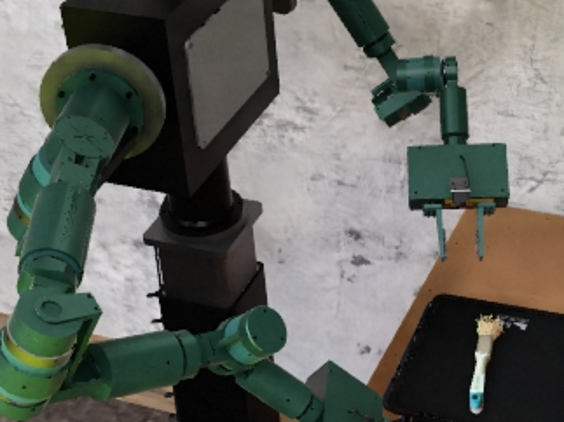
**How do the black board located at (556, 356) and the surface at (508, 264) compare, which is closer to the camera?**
The black board located at (556, 356).

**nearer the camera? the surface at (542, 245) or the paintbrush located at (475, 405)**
The paintbrush located at (475, 405).

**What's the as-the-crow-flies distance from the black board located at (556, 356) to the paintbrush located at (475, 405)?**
0.16 metres.

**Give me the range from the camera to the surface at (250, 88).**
1.94 metres.

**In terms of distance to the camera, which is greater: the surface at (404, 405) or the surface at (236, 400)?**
The surface at (236, 400).

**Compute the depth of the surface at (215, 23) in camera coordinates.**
1.79 metres.

